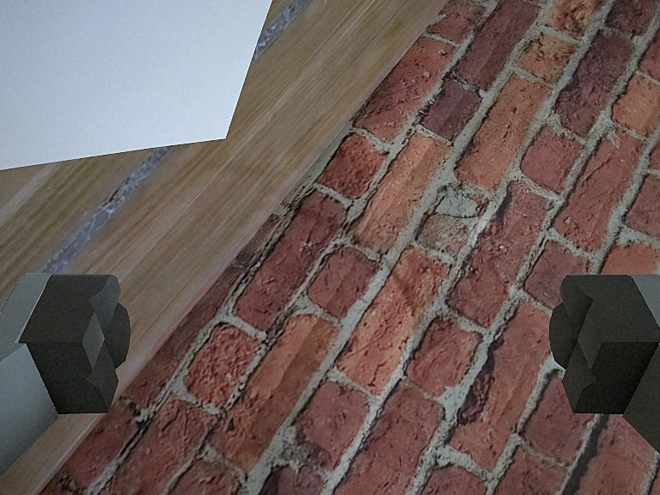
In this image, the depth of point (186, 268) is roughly 25.7 inches.
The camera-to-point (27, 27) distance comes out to 9.0 inches.
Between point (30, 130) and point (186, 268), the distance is 15.9 inches.
